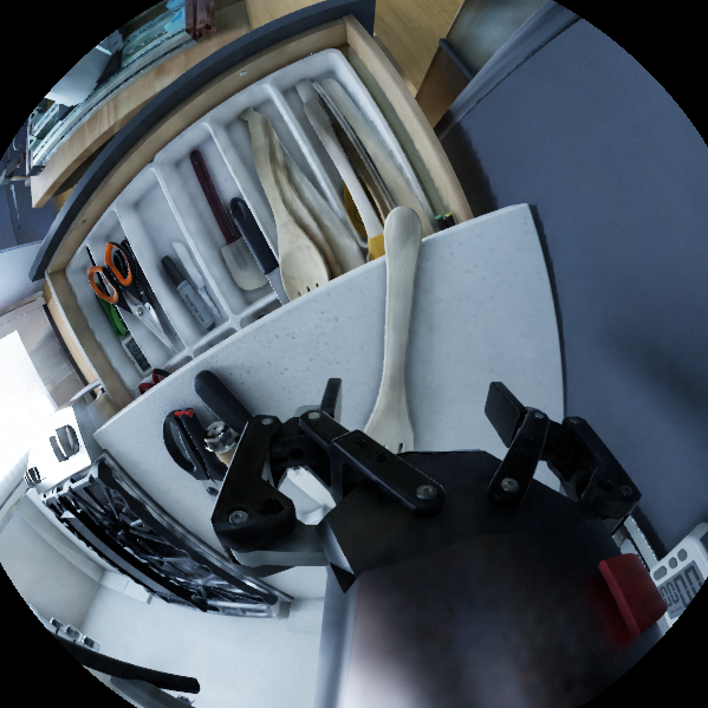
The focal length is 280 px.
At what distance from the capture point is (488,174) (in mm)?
245

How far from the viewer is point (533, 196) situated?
19.2 cm

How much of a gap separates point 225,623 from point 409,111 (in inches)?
47.30

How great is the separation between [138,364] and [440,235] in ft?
1.691

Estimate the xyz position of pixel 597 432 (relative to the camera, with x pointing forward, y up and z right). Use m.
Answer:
(0.216, -0.082, 0.262)

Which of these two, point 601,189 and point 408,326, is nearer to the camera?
point 601,189

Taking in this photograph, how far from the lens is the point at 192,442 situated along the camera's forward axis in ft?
0.941

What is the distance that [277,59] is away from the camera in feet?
0.655

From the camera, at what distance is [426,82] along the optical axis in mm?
242

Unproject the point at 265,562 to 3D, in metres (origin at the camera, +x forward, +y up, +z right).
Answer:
(0.062, -0.058, -0.025)

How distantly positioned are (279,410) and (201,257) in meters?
0.226

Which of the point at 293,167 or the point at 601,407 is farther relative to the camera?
the point at 293,167

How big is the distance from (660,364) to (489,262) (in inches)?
6.46

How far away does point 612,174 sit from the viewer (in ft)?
0.308

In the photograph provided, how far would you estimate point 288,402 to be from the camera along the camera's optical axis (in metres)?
0.277

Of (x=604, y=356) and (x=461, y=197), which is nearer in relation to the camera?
(x=604, y=356)

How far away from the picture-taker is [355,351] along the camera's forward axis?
0.254 m
